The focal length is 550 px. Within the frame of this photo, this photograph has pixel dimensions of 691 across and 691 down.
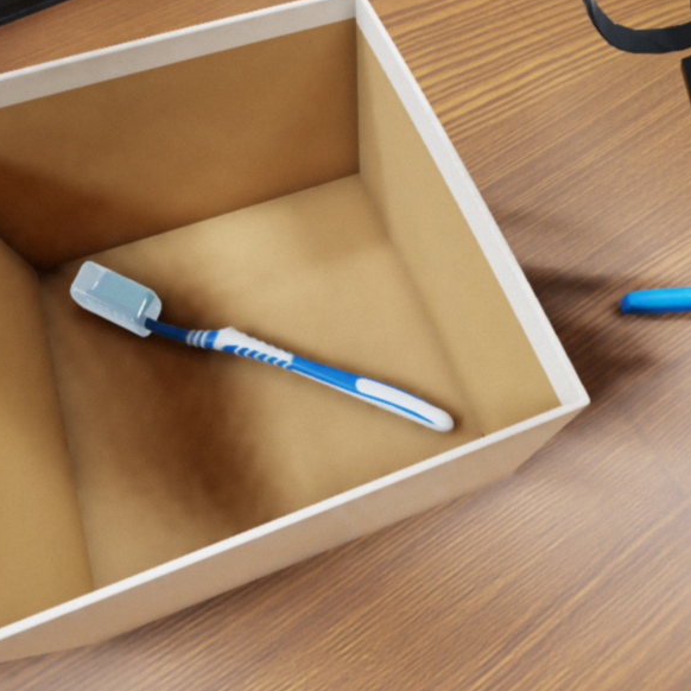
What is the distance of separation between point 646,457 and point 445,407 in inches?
3.66

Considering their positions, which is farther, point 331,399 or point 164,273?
point 164,273

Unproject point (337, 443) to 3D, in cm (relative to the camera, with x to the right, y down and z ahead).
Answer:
(-0.2, 4.5, 24.6)

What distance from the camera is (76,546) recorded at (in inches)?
8.93

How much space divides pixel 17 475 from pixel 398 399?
0.148 meters

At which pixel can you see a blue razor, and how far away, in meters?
(651, 304), 0.256 meters

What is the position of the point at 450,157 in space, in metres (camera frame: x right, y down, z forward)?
(0.036, -0.062, 0.183)

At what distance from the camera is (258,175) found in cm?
28.5

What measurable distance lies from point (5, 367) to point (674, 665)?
0.290 metres

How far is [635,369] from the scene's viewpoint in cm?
25.4

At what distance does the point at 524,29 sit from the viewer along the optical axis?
35.3 cm

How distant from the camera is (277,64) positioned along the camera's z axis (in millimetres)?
236

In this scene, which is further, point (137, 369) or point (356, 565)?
point (137, 369)

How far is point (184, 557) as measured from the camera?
0.135 meters

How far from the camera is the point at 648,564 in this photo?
0.218 m

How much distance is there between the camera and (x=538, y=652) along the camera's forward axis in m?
0.208

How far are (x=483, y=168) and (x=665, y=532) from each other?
0.682 feet

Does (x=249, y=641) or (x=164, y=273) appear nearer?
(x=249, y=641)
